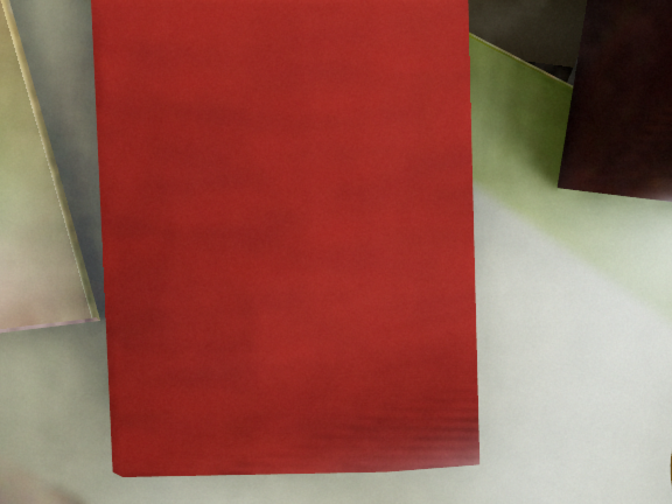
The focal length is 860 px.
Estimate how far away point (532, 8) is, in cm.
28.6
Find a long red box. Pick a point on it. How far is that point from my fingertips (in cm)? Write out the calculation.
Where the fingertips would meet: at (329, 427), depth ≈ 9.8 cm
Long red box: at (338, 155), depth ≈ 11.9 cm
Ahead = object depth - fingertip depth = 11.9 - 9.8 = 2.1 cm
Right of the fingertips ≈ 0.2 cm
Down from the fingertips ≈ -3.3 cm
Distance = √(ahead² + right² + down²) = √(2.1² + 0.2² + (-3.3)²) = 3.9 cm
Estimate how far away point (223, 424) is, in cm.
12.1
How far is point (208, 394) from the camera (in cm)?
12.1
